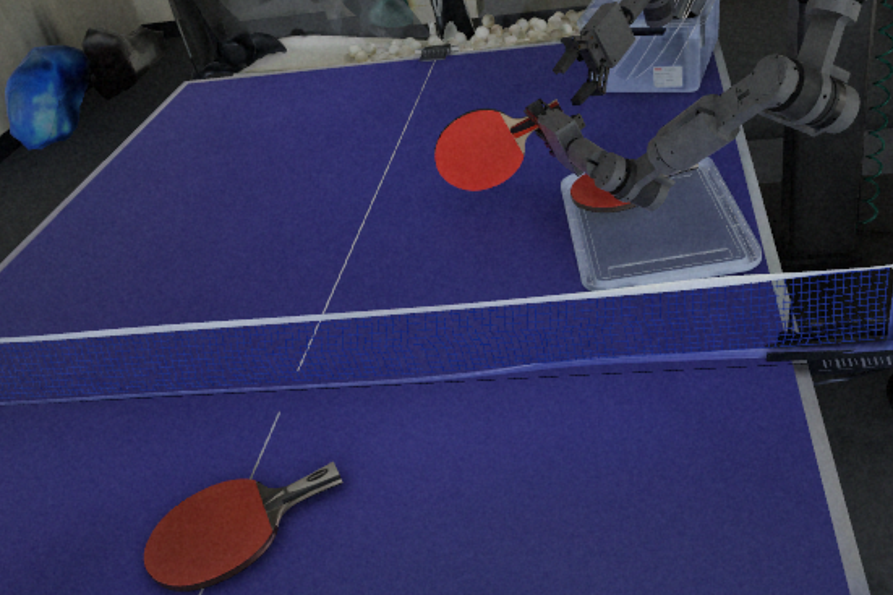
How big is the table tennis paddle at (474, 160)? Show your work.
Real size ≈ 16.9 cm
Opposite edges: (462, 189), (497, 110)
Size in pixels = √((497 − 462)² + (189 − 110)²) = 86 px
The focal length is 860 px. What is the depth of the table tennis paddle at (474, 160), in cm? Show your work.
Distance from the camera = focal length × real size ÷ size in pixels = 860 × 16.9 ÷ 86 = 169.0 cm
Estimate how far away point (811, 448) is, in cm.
107.9
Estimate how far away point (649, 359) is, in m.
1.24
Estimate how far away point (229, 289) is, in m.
1.57
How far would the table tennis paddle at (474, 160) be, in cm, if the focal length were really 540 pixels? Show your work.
Distance from the camera = focal length × real size ÷ size in pixels = 540 × 16.9 ÷ 86 = 106.1 cm
